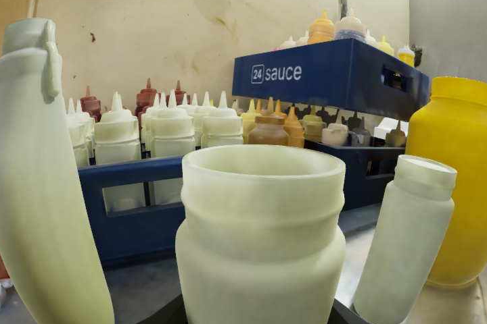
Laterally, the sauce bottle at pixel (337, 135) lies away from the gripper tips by 13 centimetres right.
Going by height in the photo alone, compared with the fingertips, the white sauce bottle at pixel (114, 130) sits higher.
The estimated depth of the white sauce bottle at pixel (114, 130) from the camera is 24 centimetres.
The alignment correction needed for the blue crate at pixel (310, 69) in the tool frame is 9 centimetres right and 16 centimetres up.
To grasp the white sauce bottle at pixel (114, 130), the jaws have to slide left.
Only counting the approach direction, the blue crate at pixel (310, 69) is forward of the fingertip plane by 37 centimetres.
